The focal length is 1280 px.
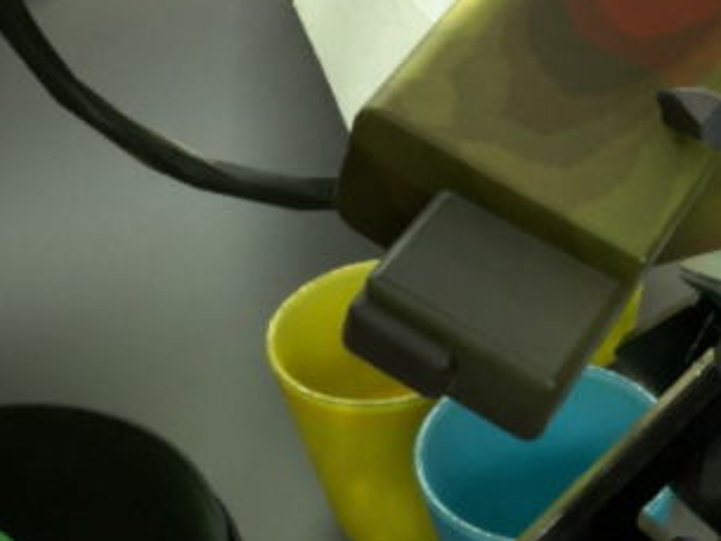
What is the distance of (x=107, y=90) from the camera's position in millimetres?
784

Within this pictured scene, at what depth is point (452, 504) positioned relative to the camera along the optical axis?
0.406 m

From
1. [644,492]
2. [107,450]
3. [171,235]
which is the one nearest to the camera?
[644,492]

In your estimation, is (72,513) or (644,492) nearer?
(644,492)

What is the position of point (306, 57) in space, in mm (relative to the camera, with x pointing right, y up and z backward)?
(-33, 130, -789)

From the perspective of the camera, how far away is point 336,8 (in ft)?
2.510

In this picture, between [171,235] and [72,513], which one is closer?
[72,513]

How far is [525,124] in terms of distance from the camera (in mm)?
135

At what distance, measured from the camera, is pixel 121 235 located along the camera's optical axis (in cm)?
65.1

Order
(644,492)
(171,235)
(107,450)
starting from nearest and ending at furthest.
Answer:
(644,492) → (107,450) → (171,235)

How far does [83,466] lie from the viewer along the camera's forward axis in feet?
1.365

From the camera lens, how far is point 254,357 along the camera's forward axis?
55.9cm

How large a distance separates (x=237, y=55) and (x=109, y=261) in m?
0.218

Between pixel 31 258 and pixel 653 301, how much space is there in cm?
30.4

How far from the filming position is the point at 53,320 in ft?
1.967

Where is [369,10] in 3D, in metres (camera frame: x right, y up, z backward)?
(0.005, 0.145, -0.716)

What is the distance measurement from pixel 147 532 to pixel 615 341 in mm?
208

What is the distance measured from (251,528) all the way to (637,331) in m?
0.198

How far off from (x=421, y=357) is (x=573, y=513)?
5.05 inches

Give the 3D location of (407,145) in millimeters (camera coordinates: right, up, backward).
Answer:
(5, 13, -134)

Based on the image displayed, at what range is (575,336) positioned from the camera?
126 mm

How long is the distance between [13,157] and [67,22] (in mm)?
177
